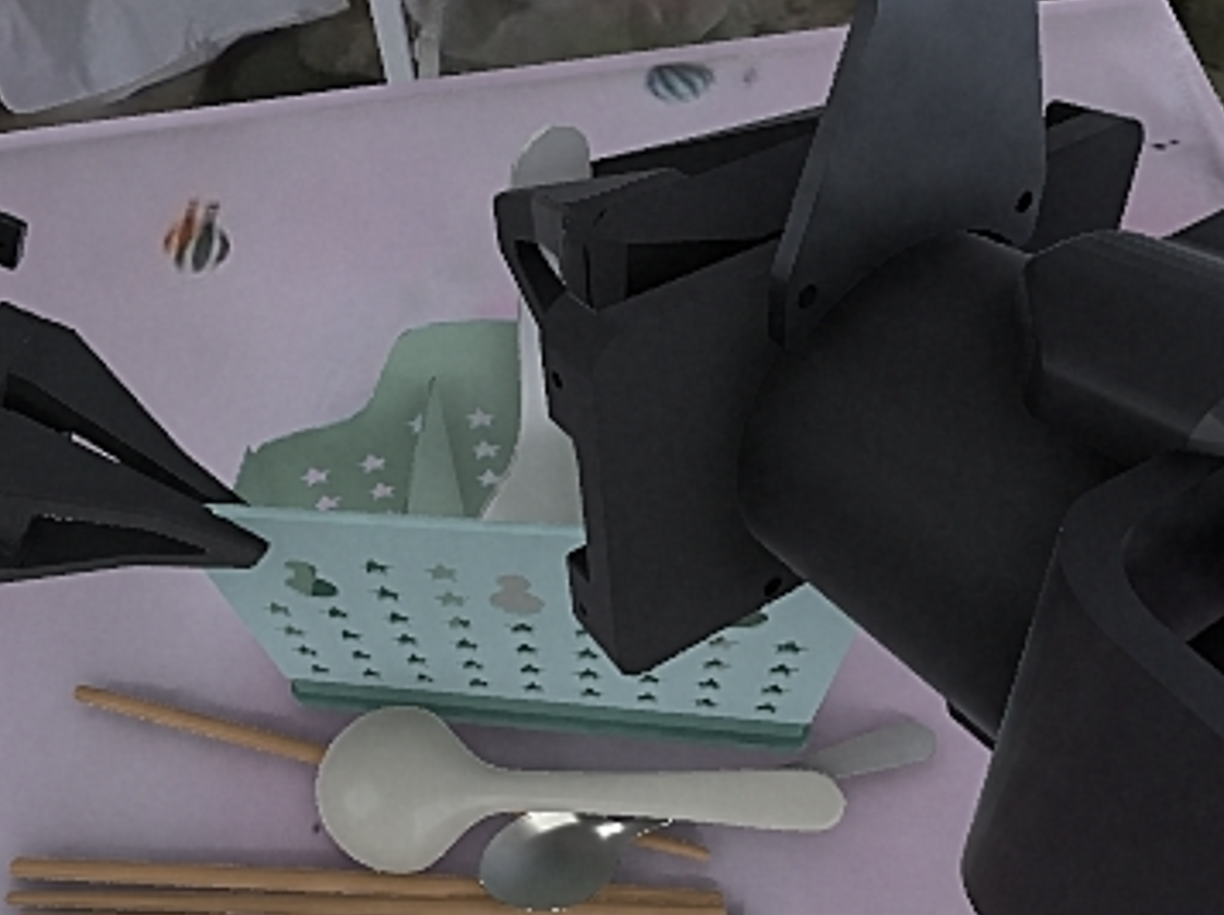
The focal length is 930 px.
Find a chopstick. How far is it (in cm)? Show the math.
Location: (649, 909)
Opposite edges: (6, 897), (726, 913)
Apparent size = sqrt((726 - 6)**2 + (913 - 897)**2) = 720 px
Actual size ~ 24.5 cm
Distance from the camera = focal length * actual size / apparent size = 930 * 24.5 / 720 = 31.6 cm
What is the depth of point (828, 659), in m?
0.27
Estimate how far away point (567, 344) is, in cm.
11.7
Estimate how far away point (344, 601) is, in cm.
27.7
